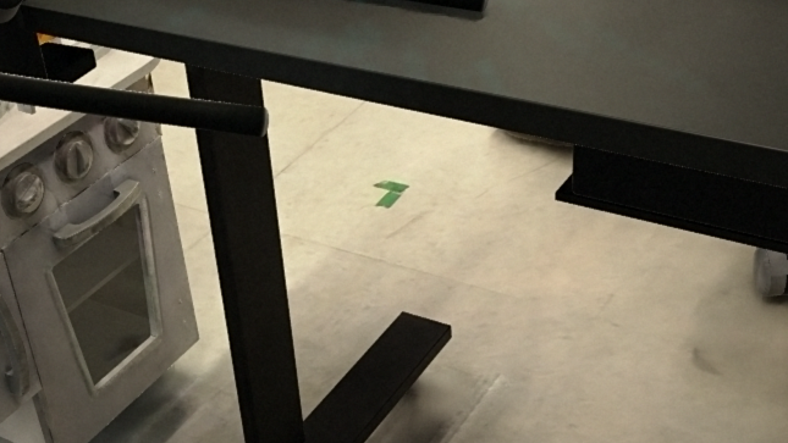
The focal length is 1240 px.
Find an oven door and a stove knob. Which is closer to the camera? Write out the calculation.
Oven door: pixel (136, 317), depth ≈ 145.5 cm
Stove knob: pixel (80, 162), depth ≈ 128.1 cm
Depths: 128.1 < 145.5
Closer: stove knob
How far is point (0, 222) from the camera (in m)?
1.225
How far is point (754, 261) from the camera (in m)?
1.628
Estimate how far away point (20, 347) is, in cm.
124.2
